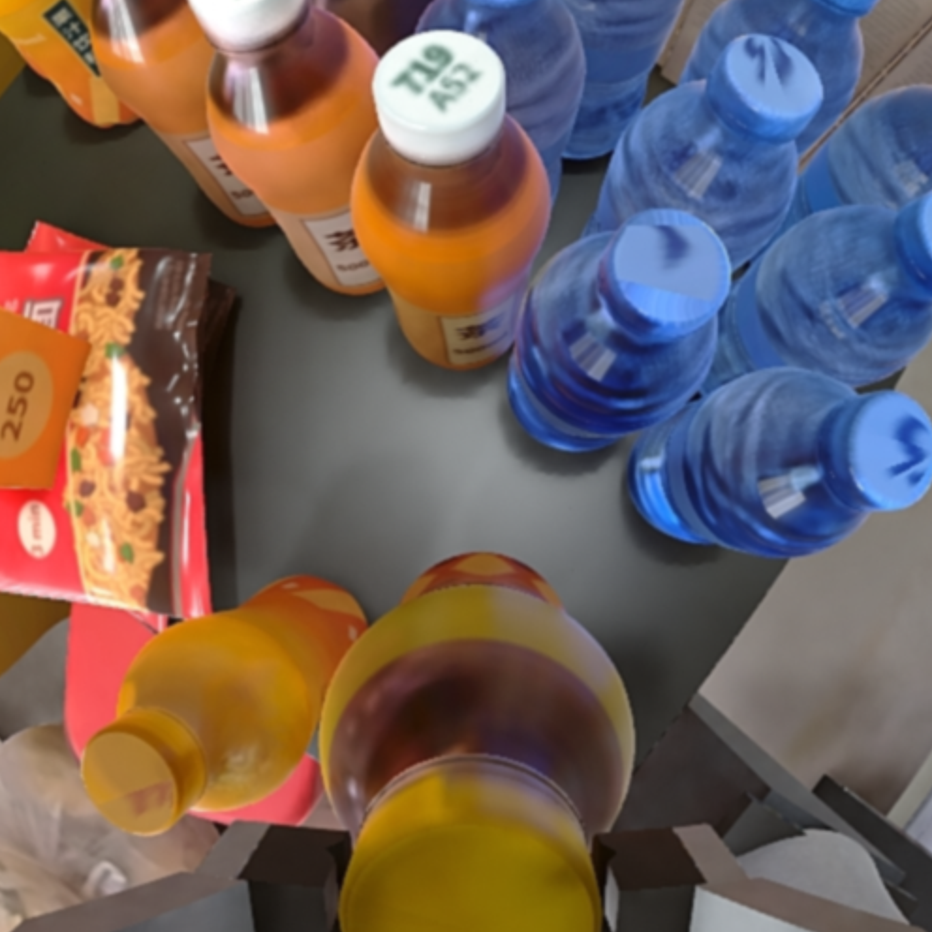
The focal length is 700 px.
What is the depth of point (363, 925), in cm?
6.9
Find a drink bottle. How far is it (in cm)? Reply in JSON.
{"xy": [446, 814], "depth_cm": 7.1}
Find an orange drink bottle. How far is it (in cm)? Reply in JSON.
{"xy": [410, 215], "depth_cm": 18.0}
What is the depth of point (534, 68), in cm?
20.3
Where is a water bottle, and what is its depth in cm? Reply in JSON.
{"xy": [737, 455], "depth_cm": 21.1}
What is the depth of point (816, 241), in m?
0.21
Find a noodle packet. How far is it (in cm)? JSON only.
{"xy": [111, 483], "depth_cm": 28.1}
